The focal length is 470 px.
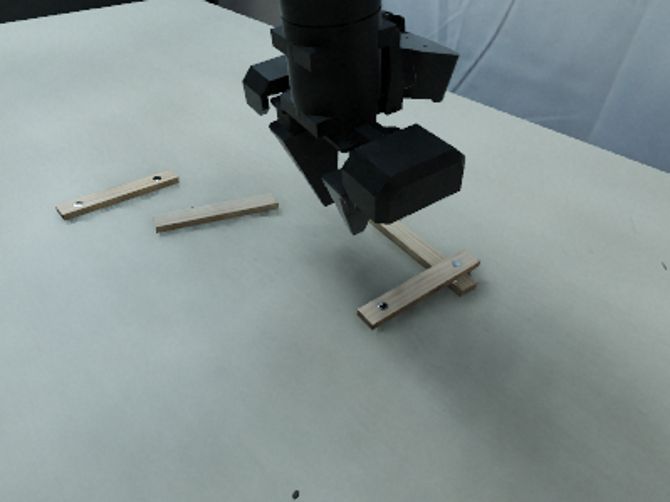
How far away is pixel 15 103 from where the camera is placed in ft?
1.80

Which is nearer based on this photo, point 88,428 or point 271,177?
point 88,428

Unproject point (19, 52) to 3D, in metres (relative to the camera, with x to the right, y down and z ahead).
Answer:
(-0.466, -0.291, 0.669)

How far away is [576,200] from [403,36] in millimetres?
271

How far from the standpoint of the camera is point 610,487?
263 millimetres

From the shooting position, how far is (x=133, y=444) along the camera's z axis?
0.25m

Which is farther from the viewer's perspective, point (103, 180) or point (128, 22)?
point (128, 22)

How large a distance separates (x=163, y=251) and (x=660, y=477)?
36.1 cm

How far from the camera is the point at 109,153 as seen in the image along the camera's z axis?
18.89 inches

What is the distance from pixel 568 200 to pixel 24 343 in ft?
1.61

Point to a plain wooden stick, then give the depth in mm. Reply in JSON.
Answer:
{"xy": [220, 210], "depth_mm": 411}

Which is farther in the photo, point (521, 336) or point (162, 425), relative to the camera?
point (521, 336)

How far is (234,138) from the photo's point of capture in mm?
526

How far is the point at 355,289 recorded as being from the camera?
14.22 inches

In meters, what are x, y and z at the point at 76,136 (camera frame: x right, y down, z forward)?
(-0.285, -0.125, 0.500)

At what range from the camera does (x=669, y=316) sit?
372 mm

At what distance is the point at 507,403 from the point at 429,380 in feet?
0.16

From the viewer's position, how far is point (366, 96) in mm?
284
